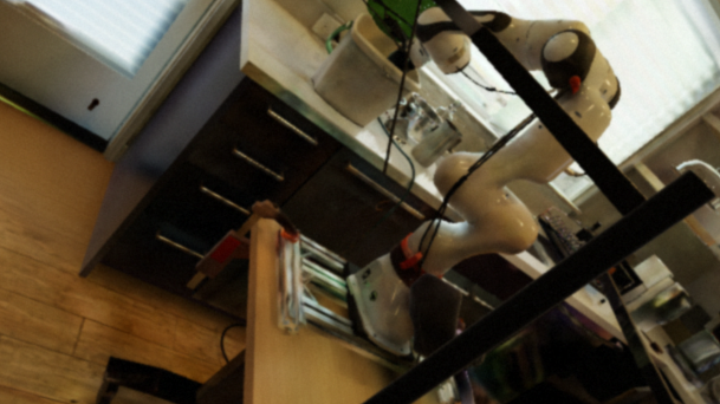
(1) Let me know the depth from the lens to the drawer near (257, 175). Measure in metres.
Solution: 1.55
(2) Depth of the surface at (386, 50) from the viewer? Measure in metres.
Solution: 1.61
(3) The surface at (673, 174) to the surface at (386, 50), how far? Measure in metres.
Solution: 1.86
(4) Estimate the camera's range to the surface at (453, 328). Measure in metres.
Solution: 1.05
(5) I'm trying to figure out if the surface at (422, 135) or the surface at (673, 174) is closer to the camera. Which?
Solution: surface at (422, 135)
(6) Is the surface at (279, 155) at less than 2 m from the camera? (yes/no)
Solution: Yes.
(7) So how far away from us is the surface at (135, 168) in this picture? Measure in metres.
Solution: 1.80
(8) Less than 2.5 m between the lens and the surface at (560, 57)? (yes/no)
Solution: Yes.
